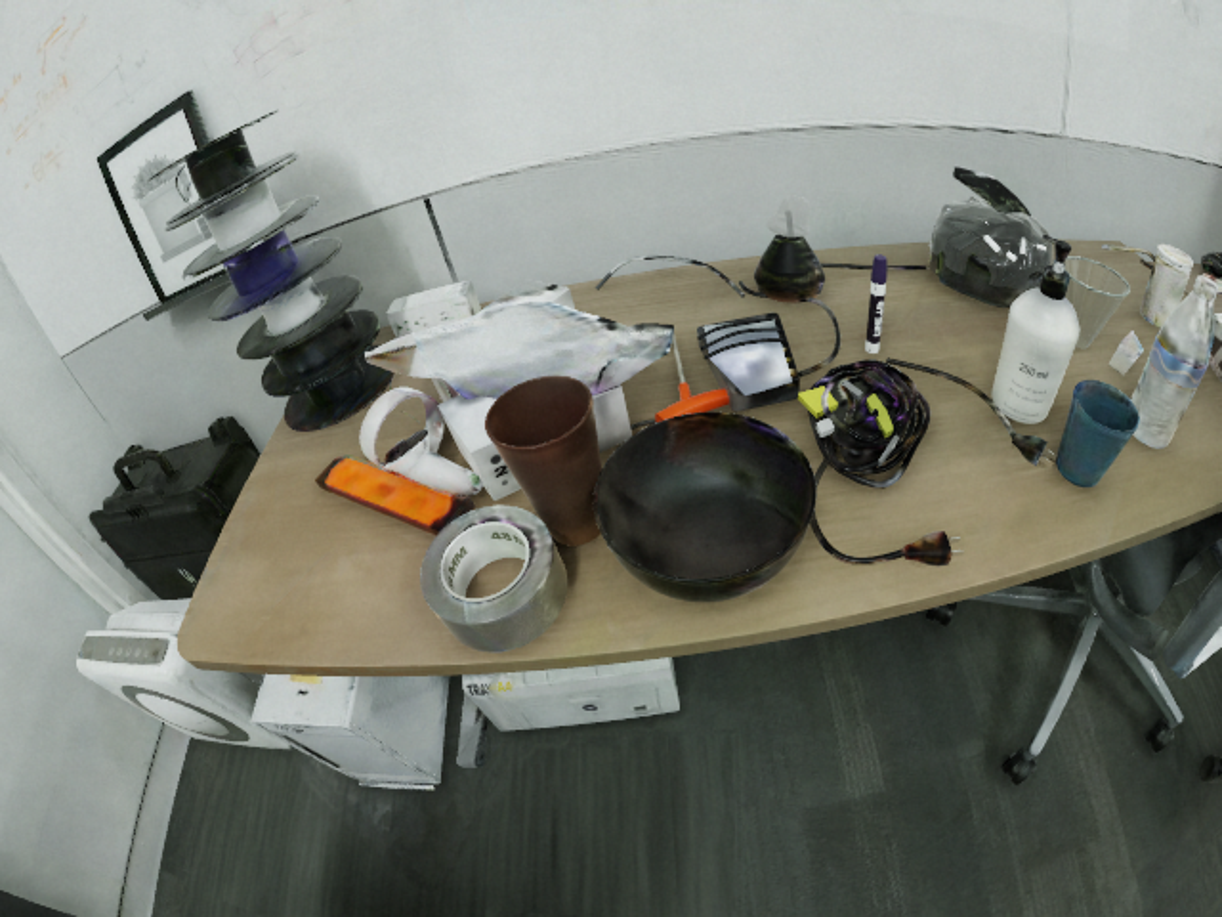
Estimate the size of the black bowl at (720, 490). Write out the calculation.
Actual size ≈ 16.7 cm
Edges: (594, 508), (815, 508)
Size in the image = 815 - 594 = 221 px
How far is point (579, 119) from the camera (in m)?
0.69
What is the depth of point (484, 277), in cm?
87.1
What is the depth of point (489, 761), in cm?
103.4
